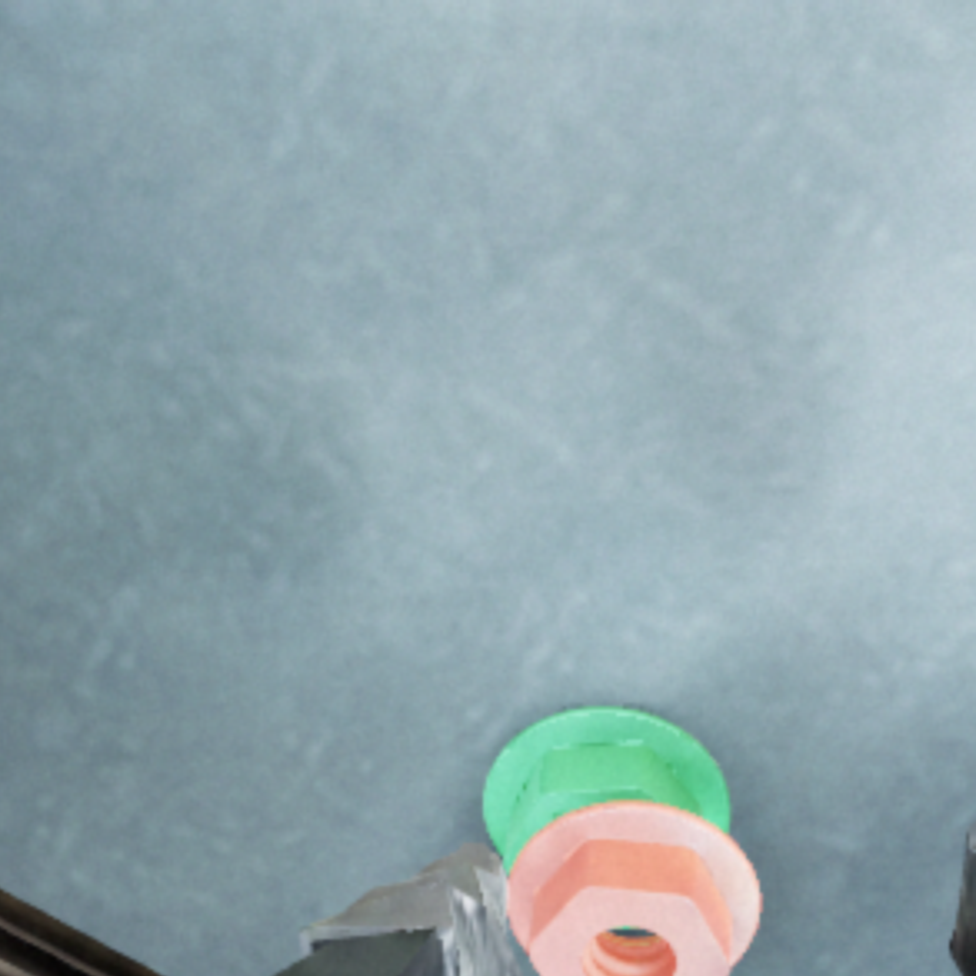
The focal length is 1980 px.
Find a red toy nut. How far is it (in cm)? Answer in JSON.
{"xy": [594, 864], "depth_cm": 25.6}
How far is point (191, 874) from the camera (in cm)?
28.6
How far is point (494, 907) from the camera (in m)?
0.201
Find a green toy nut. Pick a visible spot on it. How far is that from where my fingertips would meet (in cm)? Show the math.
Where the fingertips would meet: pixel (738, 885), depth ≈ 21.3 cm
Green toy nut: pixel (534, 787), depth ≈ 26.6 cm
Forward = object depth - fingertip depth = 26.6 - 21.3 = 5.3 cm
Right of the fingertips ≈ -2.7 cm
Down from the fingertips ≈ -0.5 cm
Total distance = √(forward² + right² + down²) = √(5.3² + (-2.7)² + (-0.5)²) = 6.0 cm
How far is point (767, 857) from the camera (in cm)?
28.3
